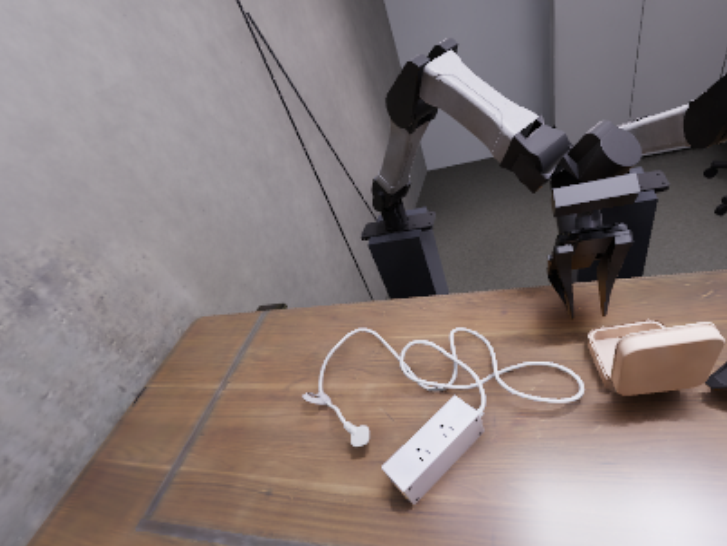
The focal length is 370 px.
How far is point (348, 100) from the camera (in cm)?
188.5
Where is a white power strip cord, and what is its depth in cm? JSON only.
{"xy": [358, 438], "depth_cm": 54.4}
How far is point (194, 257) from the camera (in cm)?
99.6
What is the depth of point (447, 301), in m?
0.735
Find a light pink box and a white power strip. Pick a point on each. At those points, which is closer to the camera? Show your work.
Light pink box: at (639, 362), depth ≈ 42.2 cm
White power strip: at (411, 467), depth ≈ 47.1 cm
Compare the depths: 42.2 < 47.1
Closer to the camera: light pink box
